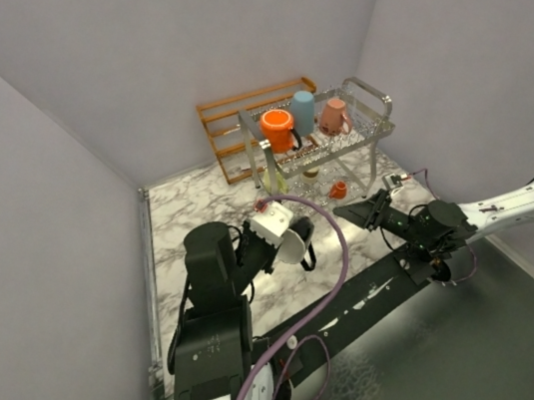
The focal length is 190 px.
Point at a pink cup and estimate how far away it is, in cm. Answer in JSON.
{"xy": [334, 126], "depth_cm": 52.0}
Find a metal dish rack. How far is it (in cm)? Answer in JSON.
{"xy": [249, 120], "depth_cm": 47.9}
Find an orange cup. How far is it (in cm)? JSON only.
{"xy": [278, 137], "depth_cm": 46.4}
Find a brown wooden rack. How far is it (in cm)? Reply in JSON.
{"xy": [236, 155], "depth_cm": 95.5}
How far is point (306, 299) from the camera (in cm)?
59.0
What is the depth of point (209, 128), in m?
0.834
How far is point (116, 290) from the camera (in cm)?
53.3
